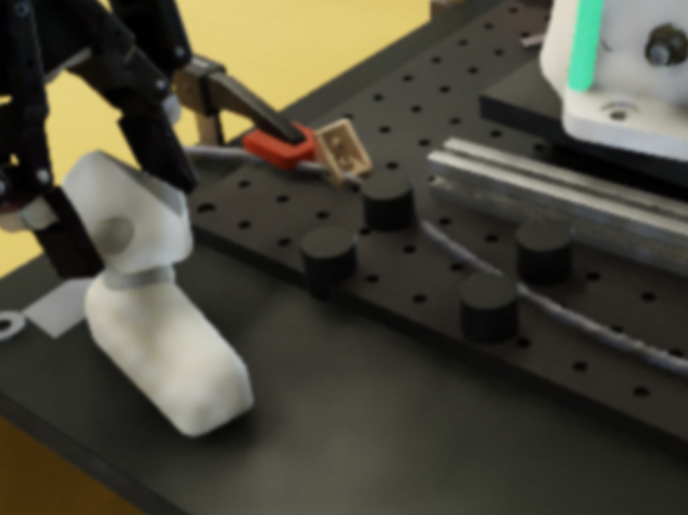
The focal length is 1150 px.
camera to the handheld controller @ (131, 233) distance pls
Answer: 45.1 centimeters
How far is point (117, 213) from me, looking through this camera?
Answer: 45.3 centimeters
What's the range from the camera to point (5, 86)?
Answer: 41.1 centimeters
Give me the depth of point (642, 79).
Answer: 48.2 centimeters
How much larger is the depth of point (426, 27) than that of point (146, 410)?
Answer: 25.9 centimeters
